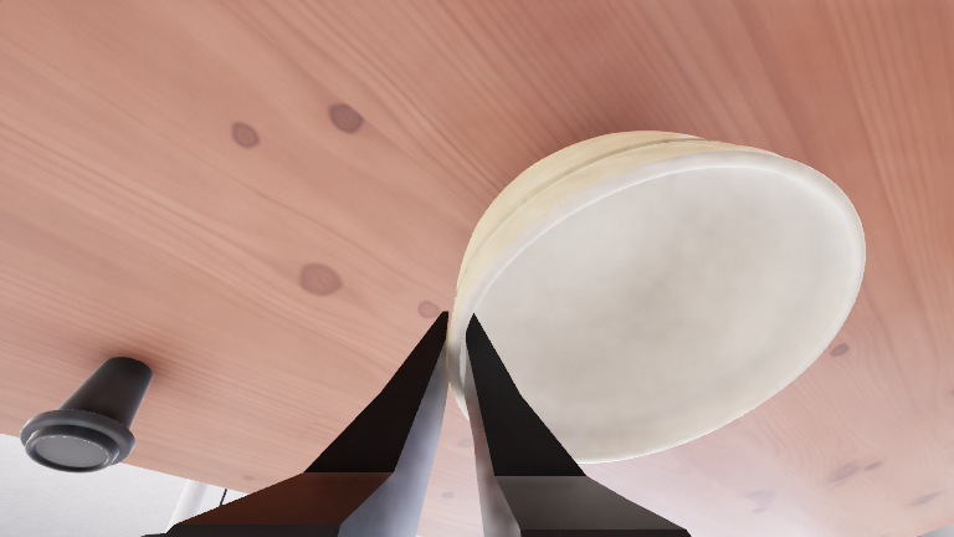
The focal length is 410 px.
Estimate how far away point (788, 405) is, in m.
0.305
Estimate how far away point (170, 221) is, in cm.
15.8
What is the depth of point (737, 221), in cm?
13.9
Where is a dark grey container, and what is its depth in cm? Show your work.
Pixel: (75, 435)
Endpoints: (73, 392), (125, 459)
Apparent span = √((125 − 73)² + (459 − 392)²) = 85 px
Physical span ≈ 3.6 cm
Depth = focal length × physical span ÷ apparent span = 410 × 3.6 ÷ 85 = 17.4 cm
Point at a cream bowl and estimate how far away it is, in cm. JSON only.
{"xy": [663, 246], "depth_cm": 16.4}
